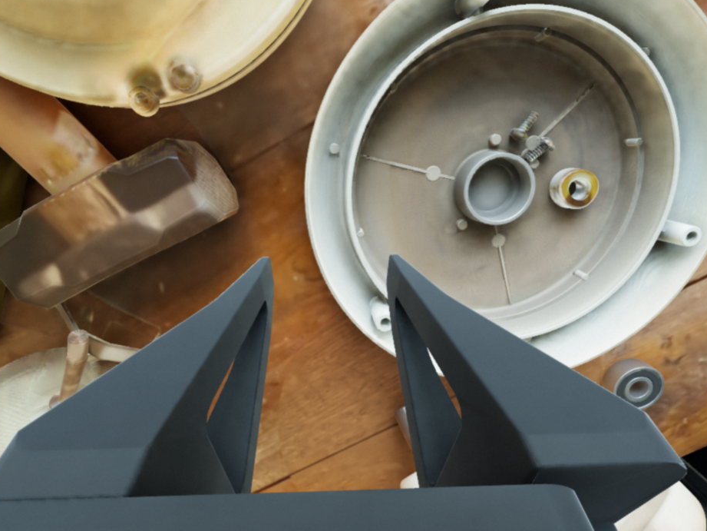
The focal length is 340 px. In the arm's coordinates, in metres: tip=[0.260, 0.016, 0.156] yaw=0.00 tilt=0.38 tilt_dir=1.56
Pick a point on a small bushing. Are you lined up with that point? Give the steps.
Small bushing: at (584, 186)
Where the gripper would land: (328, 230)
Gap right in the image ≈ 0.136 m
Gap up in the image ≈ 0.019 m
Image right, in the arm's axes = (cos(yaw), sin(yaw)) = (cos(0.00), sin(0.00)) = (1.000, 0.000)
Image up, in the arm's axes = (-sin(yaw), cos(yaw)) = (0.000, 1.000)
Move = gap right · image right + gap up · image up = 0.136 · (1.000, 0.000) + 0.019 · (0.000, 1.000) = (0.136, 0.019) m
Target = tip + move = (0.260, 0.016) + (0.136, 0.019) = (0.396, 0.035) m
Distance to move = √(0.136² + 0.019²) = 0.137 m
Lined up (within 0.02 m)? 0.137 ≥ 0.02, so no
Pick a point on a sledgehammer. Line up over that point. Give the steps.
Sledgehammer: at (140, 193)
Where the gripper would land: (328, 230)
Gap right in the image ≈ -0.077 m
Gap up in the image ≈ 0.025 m
Image right, in the arm's axes = (cos(yaw), sin(yaw)) = (cos(0.00), sin(0.00)) = (1.000, 0.000)
Image up, in the arm's axes = (-sin(yaw), cos(yaw)) = (0.000, 1.000)
Move = gap right · image right + gap up · image up = -0.077 · (1.000, 0.000) + 0.025 · (0.000, 1.000) = (-0.077, 0.025) m
Target = tip + move = (0.260, 0.016) + (-0.077, 0.025) = (0.183, 0.041) m
Distance to move = √((-0.077)² + 0.025²) = 0.081 m
Lined up before moving (within 0.02 m)? 0.081 ≥ 0.02, so no
